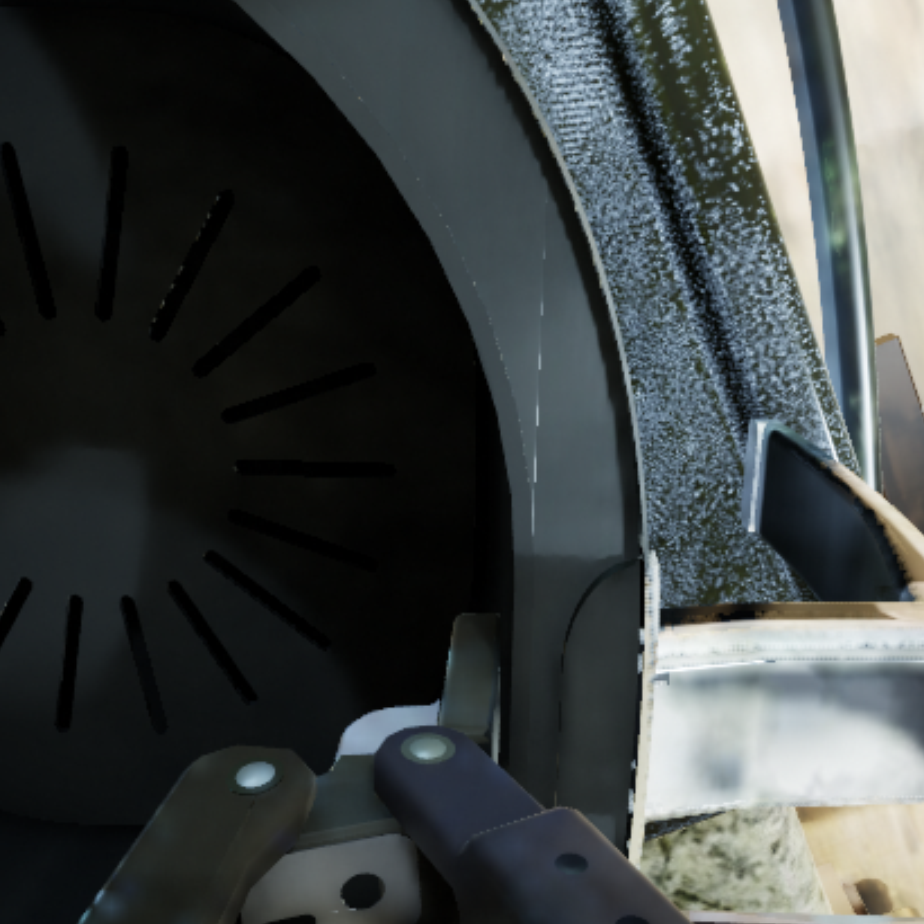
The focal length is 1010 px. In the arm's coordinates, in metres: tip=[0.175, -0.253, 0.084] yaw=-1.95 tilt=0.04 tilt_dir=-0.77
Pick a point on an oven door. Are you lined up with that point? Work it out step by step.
Oven door: at (801, 34)
Going straight down, the gripper lands at: (630, 457)
Offset right in the image ≈ 0.058 m
Offset up in the image ≈ 0.128 m
Image right, in the arm's axes = (cos(yaw), sin(yaw)) = (cos(-1.95), sin(-1.95)) = (-0.370, -0.929)
Image up, in the arm's axes = (-sin(yaw), cos(yaw)) = (0.929, -0.370)
Move = offset right × image right + offset up × image up = 0.058 × (-0.370, -0.929) + 0.128 × (0.929, -0.370) = (0.097, -0.101) m
Goal = tip + move = (0.175, -0.253) + (0.097, -0.101) = (0.272, -0.354) m
Distance to move = √(0.097² + (-0.101)²) = 0.140 m
Lined up (within 0.02 m)? 0.140 ≥ 0.02, so no
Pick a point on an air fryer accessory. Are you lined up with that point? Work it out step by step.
Air fryer accessory: at (70, 422)
Going straight down, the gripper lands at: (630, 457)
Offset right in the image ≈ -0.141 m
Offset up in the image ≈ 0.017 m
Image right, in the arm's axes = (cos(yaw), sin(yaw)) = (cos(-1.95), sin(-1.95)) = (-0.370, -0.929)
Image up, in the arm's axes = (-sin(yaw), cos(yaw)) = (0.929, -0.370)
Move = offset right × image right + offset up × image up = -0.141 × (-0.370, -0.929) + 0.017 × (0.929, -0.370) = (0.068, 0.125) m
Goal = tip + move = (0.175, -0.253) + (0.068, 0.125) = (0.243, -0.128) m
Distance to move = √(0.068² + 0.125²) = 0.142 m
Lined up (within 0.02 m)? 0.142 ≥ 0.02, so no
